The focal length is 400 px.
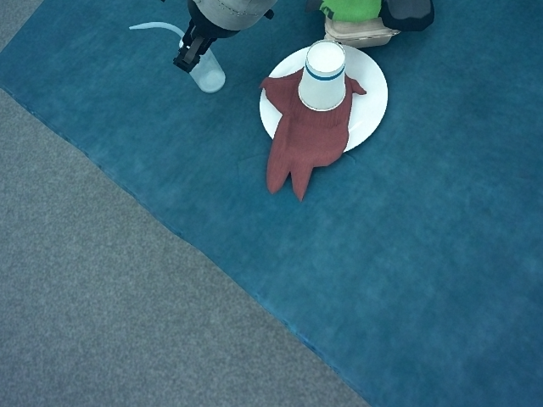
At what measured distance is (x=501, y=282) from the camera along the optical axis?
51.8 cm

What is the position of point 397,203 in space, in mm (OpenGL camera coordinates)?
(181, 1, -578)

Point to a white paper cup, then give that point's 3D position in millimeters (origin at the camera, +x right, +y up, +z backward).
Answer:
[316,89], at (62, 160, -563)

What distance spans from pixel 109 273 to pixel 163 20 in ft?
3.318

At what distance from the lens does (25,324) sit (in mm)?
1509

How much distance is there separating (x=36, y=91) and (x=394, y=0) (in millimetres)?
692

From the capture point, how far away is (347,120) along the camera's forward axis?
0.618 metres

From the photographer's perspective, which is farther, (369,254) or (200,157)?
(200,157)

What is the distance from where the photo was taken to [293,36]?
27.67 inches

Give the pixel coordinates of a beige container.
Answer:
(354, 43)

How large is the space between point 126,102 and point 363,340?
1.895ft

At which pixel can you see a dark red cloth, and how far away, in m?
(300, 142), 0.618 m

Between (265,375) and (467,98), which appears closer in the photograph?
(467,98)

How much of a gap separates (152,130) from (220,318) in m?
0.814

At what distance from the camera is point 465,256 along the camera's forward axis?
0.537m

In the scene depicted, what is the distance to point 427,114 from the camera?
606 millimetres

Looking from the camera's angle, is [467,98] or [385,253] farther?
[467,98]

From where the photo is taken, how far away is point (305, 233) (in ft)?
1.956

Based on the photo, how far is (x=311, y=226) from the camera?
597 mm

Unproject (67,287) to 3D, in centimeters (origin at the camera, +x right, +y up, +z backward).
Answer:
(-76.6, -31.4, -151.3)
